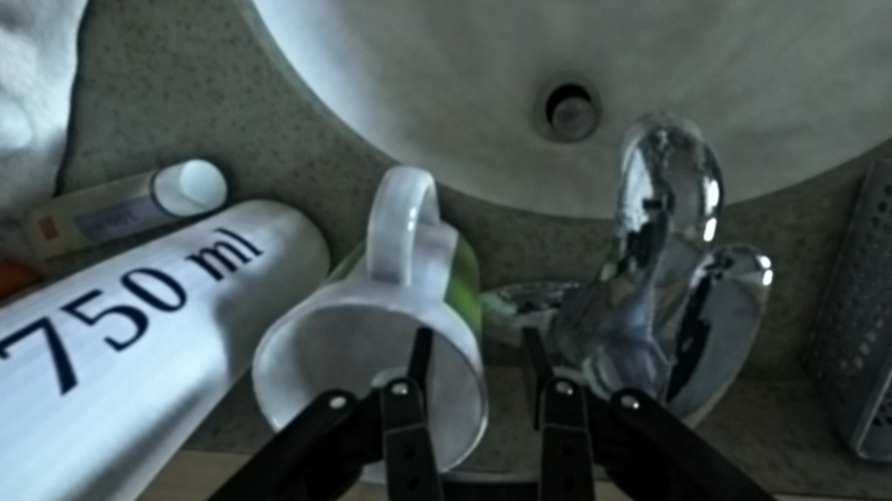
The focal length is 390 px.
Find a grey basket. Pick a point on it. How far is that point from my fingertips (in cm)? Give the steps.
Where the fingertips would meet: at (476, 346), depth ≈ 17.2 cm
Grey basket: at (870, 249), depth ≈ 20.3 cm
Ahead = object depth - fingertip depth = 20.3 - 17.2 = 3.1 cm
Right of the fingertips ≈ 20.4 cm
Down from the fingertips ≈ -4.0 cm
Distance = √(ahead² + right² + down²) = √(3.1² + 20.4² + (-4.0)²) = 21.0 cm
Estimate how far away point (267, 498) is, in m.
0.089
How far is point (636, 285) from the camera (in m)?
0.162
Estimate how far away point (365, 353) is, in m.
0.216
